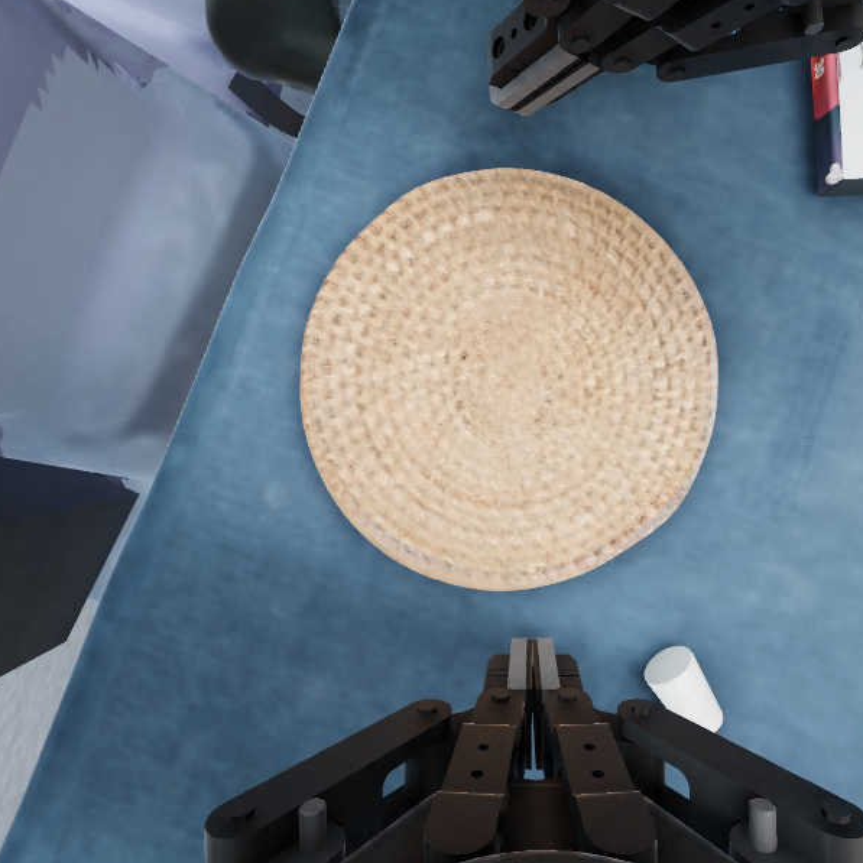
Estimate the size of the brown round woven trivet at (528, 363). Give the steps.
Actual span ≈ 15.6 cm
Endpoints: (331, 495), (680, 262)
Apparent span = √((680 − 331)² + (495 − 262)²) = 420 px
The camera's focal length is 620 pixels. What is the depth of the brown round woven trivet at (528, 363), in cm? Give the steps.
Depth = focal length × actual span / apparent span = 620 × 15.6 / 420 = 23.0 cm
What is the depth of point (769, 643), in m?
0.242
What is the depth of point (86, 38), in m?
0.301
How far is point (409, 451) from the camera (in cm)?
22.7
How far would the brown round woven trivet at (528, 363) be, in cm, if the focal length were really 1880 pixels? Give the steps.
Depth = focal length × actual span / apparent span = 1880 × 15.6 / 420 = 69.8 cm
